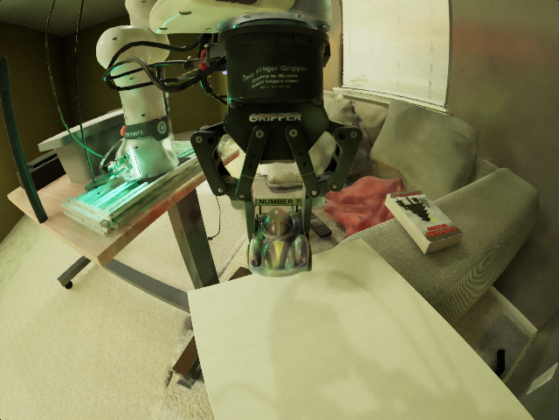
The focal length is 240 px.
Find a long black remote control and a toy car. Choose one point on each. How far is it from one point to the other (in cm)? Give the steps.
Long black remote control: pixel (323, 232), depth ≈ 88.2 cm
Toy car: pixel (283, 234), depth ≈ 21.7 cm
Difference in the image plane ≈ 17.2 cm
Depth difference = 88.2 - 21.7 = 66.5 cm
Distance = √(difference in the image plane² + depth difference²) = √(17.2² + 66.5²) = 68.7 cm
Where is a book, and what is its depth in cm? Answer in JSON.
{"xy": [418, 216], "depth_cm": 45.1}
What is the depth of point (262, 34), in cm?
12.1
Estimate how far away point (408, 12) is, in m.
1.06
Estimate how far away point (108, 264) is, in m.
1.14
